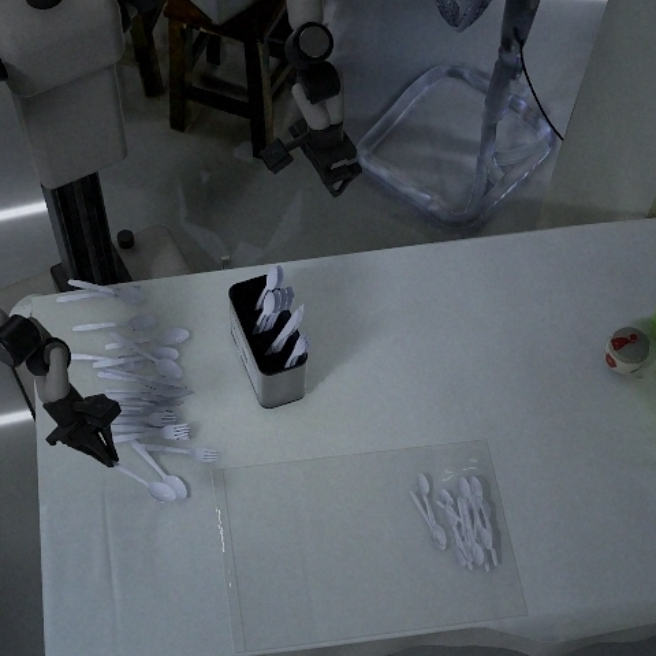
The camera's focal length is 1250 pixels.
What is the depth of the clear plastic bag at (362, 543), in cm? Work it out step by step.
Actual span ≈ 45.6 cm
Endpoints: (221, 562), (506, 525)
Apparent span = √((506 - 221)² + (562 - 525)²) = 287 px
Depth = focal length × actual span / apparent span = 1250 × 45.6 / 287 = 198.6 cm
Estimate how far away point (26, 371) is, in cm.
280.2
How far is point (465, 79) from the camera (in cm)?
335.2
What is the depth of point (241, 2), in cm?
293.3
